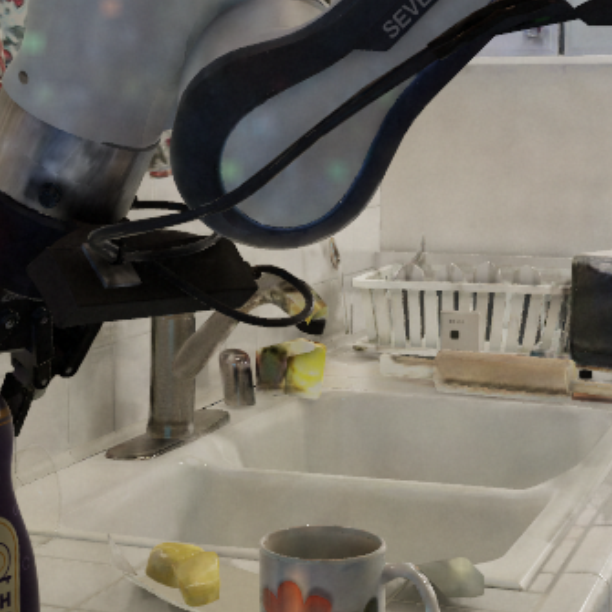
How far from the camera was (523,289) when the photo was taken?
7.407ft

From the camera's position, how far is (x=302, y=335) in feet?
7.497

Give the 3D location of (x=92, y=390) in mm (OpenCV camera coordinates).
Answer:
(-246, 97, 1640)

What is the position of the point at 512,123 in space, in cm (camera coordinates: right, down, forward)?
(36.7, -32.4, 254.2)

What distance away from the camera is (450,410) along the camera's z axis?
1.972m

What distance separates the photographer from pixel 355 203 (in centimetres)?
67.0

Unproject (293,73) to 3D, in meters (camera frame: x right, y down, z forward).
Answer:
(-0.006, -0.103, 0.637)

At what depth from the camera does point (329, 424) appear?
202.1 centimetres

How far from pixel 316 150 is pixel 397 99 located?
0.044 meters

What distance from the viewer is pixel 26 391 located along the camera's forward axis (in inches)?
33.76

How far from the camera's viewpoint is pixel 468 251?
259.5cm

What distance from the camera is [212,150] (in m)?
0.646

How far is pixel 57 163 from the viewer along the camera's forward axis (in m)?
0.731
